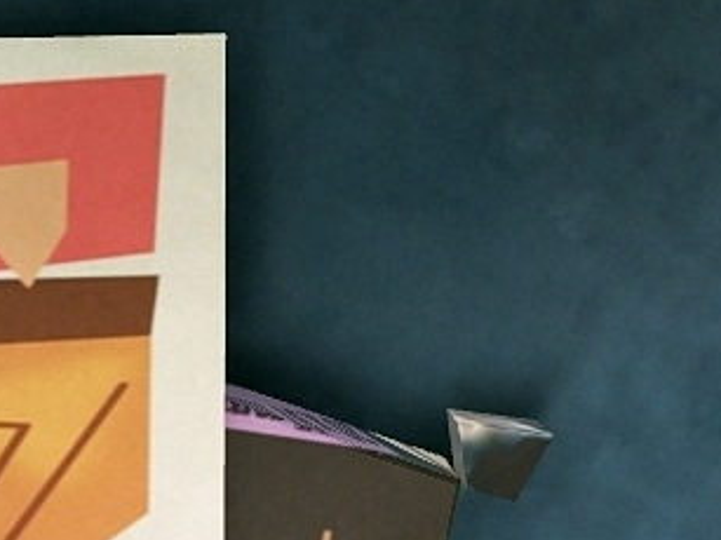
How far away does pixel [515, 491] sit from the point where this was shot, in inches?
Close to 9.9 in.

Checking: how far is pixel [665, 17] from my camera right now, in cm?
Around 26.4 cm.

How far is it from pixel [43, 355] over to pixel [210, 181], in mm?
Looks like 33 mm.

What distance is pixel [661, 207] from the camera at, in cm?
I'd estimate 26.6 cm.

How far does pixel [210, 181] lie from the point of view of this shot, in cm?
Approximately 24.2 cm.

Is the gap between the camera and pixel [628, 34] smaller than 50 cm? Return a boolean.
true

